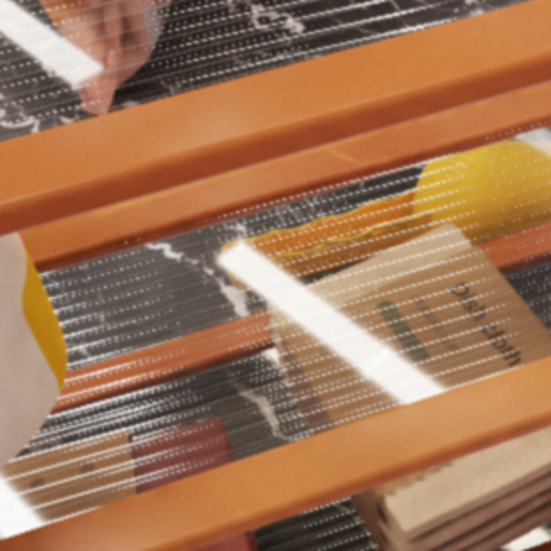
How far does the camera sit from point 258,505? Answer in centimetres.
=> Roughly 30.3 cm
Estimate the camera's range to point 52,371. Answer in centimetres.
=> Roughly 32.5 cm
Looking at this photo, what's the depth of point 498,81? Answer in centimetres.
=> Roughly 20.9 cm
